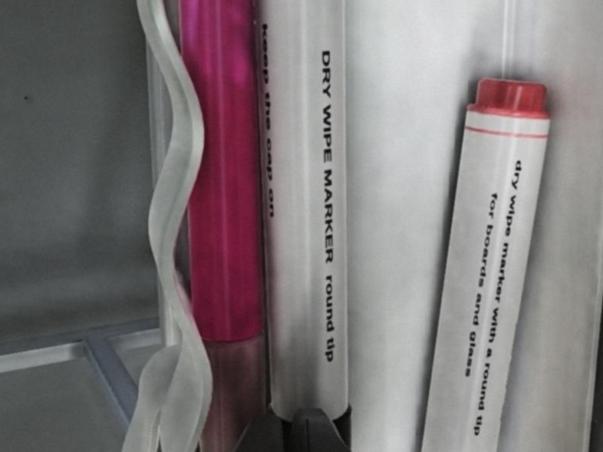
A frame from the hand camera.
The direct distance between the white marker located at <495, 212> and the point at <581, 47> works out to 36 millimetres.
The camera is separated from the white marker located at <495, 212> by 158 millimetres.
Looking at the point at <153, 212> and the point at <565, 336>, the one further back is the point at <565, 336>.
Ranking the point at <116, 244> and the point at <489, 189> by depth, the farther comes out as the point at <116, 244>.
